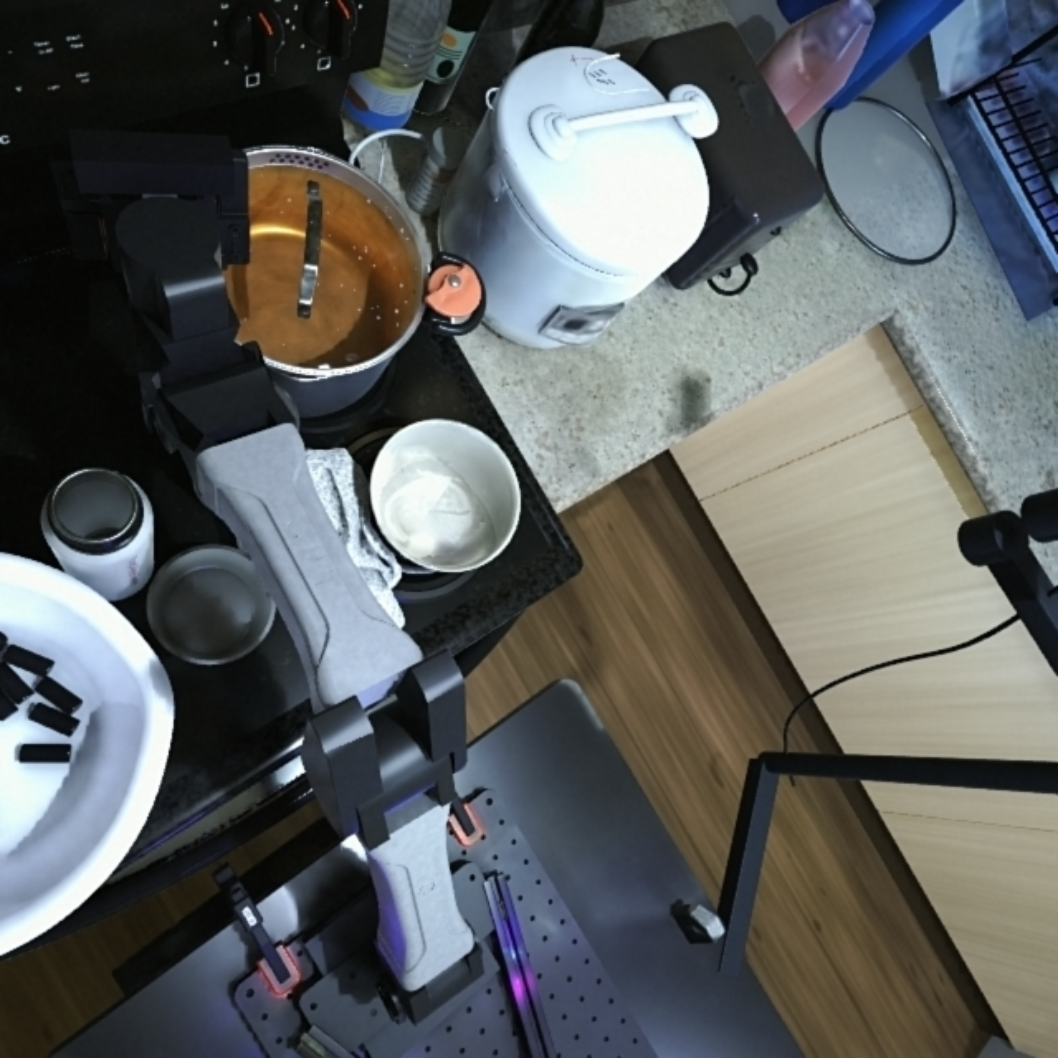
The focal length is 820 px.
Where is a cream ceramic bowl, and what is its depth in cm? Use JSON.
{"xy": [424, 509], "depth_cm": 87.7}
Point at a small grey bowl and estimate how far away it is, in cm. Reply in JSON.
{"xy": [209, 625], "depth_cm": 78.5}
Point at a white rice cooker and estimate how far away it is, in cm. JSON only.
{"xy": [551, 228], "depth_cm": 83.1}
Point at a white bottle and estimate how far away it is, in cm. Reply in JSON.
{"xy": [86, 521], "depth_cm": 71.3}
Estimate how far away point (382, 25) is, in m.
0.78
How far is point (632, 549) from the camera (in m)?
2.07
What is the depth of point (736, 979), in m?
0.97
